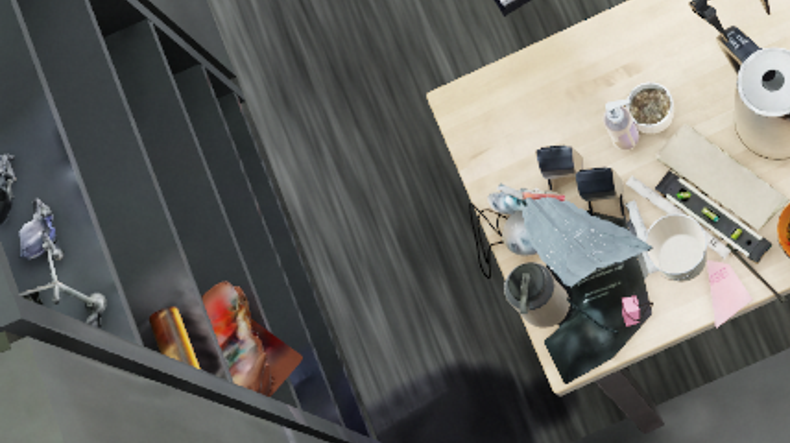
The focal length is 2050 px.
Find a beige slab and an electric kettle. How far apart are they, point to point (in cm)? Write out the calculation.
Beige slab: at (741, 183), depth ≈ 353.1 cm
Electric kettle: at (776, 106), depth ≈ 333.9 cm
Gap in the image plane ≈ 12.8 cm
Depth gap = 353.1 − 333.9 = 19.2 cm
Distance = √(gap in the image plane² + depth gap²) = √(12.8² + 19.2²) = 23.1 cm
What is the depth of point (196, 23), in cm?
456.4
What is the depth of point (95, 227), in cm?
312.0
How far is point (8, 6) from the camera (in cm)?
320.8
